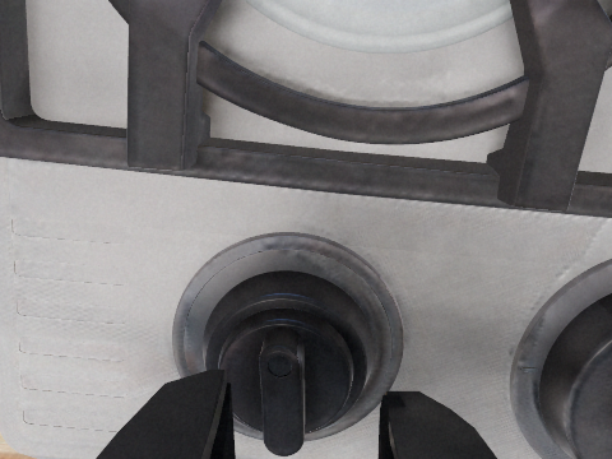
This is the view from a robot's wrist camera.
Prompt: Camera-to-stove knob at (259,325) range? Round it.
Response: 4 inches.

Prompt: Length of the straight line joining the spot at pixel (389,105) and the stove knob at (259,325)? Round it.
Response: 2 inches.

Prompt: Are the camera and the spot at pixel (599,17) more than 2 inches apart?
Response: Yes.

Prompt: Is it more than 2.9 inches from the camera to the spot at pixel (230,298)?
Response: Yes.

